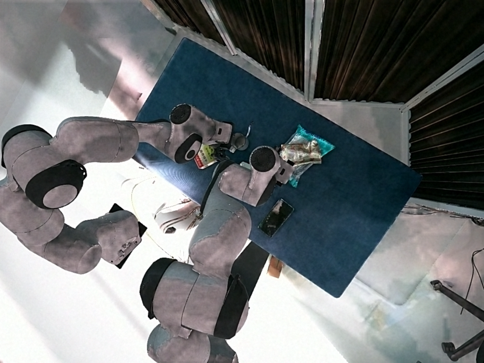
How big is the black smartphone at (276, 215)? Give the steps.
Physical size ≈ 16.1 cm
Edges: (264, 232), (287, 203)
Size in the image = √((287 − 264)² + (232 − 203)²) = 37 px
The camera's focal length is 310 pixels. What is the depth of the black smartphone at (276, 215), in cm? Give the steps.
Distance = focal length × physical size / size in the image = 310 × 16.1 / 37 = 134.9 cm
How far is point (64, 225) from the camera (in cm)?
91.0
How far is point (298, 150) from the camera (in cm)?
122.0
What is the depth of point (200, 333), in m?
0.615
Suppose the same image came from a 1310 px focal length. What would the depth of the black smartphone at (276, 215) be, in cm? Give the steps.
Distance = focal length × physical size / size in the image = 1310 × 16.1 / 37 = 570.0 cm
